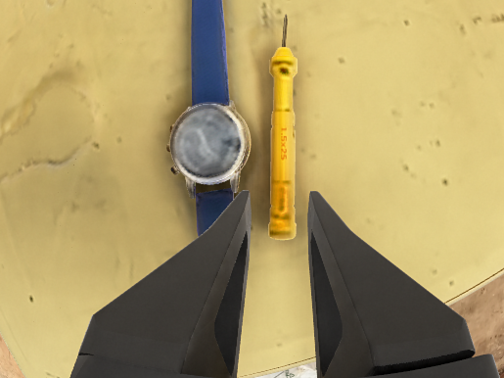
* **lateral correction for the blue strap watch located at x=224, y=133:** Left
* **the spot at x=187, y=42 L/R of the fingertips:** Left
* **tool tip to the spot at x=217, y=97:** 52 millimeters
